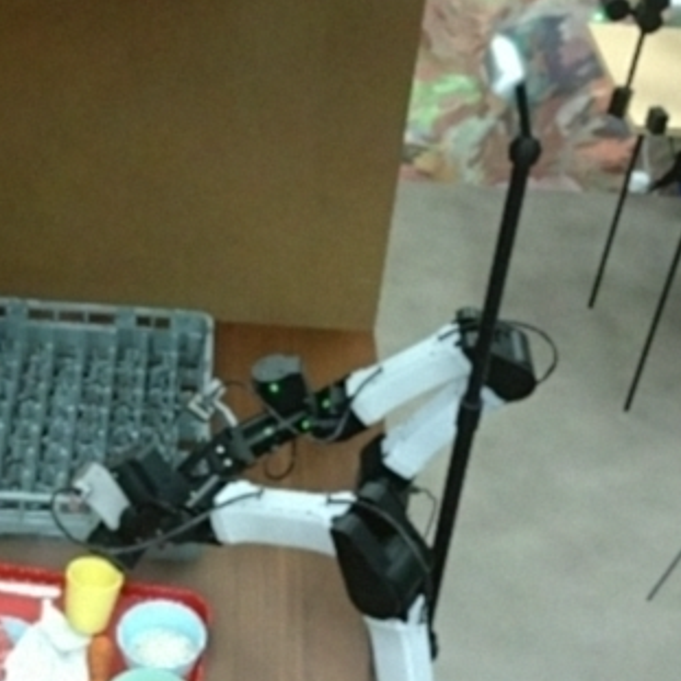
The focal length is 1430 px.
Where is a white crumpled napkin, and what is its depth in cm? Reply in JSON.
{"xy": [42, 658], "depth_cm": 194.6}
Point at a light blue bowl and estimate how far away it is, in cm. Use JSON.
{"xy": [141, 616], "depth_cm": 200.9}
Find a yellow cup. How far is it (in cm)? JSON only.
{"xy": [82, 598], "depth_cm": 196.7}
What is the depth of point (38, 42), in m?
2.29
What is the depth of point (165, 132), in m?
2.38
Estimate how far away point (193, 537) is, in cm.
168.5
